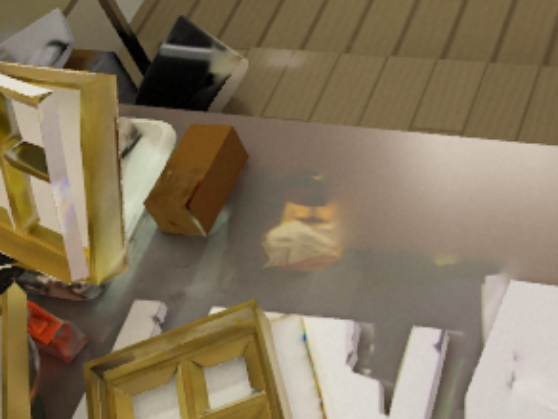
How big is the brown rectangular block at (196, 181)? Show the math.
Physical size ≈ 20.4 cm
Edges: (167, 233), (230, 124)
Size in pixels = √((230 − 167)² + (233 − 124)²) = 126 px
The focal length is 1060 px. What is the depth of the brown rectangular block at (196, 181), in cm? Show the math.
Depth = focal length × physical size / size in pixels = 1060 × 20.4 / 126 = 171.6 cm
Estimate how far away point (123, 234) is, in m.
1.39
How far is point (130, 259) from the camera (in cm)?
171.2
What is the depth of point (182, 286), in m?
1.65
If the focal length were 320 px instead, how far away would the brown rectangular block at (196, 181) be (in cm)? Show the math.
Depth = focal length × physical size / size in pixels = 320 × 20.4 / 126 = 51.8 cm
